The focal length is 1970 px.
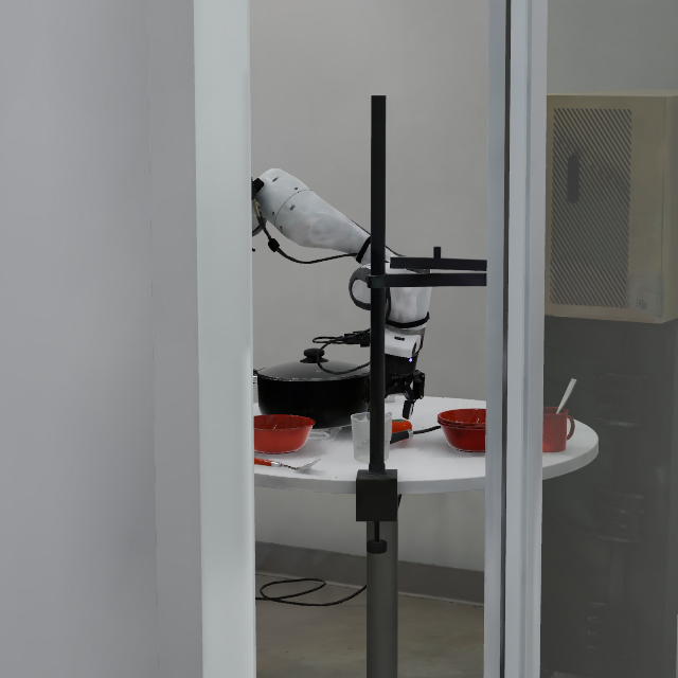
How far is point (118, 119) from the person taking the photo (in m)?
2.223

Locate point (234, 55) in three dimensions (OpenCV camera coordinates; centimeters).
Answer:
(-12.9, -35.0, 243.6)

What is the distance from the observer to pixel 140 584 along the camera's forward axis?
2.327m

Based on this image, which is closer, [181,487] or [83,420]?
[83,420]

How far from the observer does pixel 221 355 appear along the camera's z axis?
2.457 metres

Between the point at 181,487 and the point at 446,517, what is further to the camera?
the point at 446,517

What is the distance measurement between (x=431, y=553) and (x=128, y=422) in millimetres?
3331

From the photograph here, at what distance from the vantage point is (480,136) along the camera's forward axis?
5.300 metres

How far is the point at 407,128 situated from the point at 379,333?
1805mm

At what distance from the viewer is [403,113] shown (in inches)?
212.58

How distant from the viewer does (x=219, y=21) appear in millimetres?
2401

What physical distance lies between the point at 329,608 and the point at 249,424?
299.6 cm

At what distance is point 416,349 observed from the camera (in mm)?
4004

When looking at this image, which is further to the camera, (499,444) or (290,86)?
(290,86)

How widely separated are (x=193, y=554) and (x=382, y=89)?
3.153 m

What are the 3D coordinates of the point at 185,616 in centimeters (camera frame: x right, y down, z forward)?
(-18.8, 34.0, 242.2)

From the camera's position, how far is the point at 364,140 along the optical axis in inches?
215.17
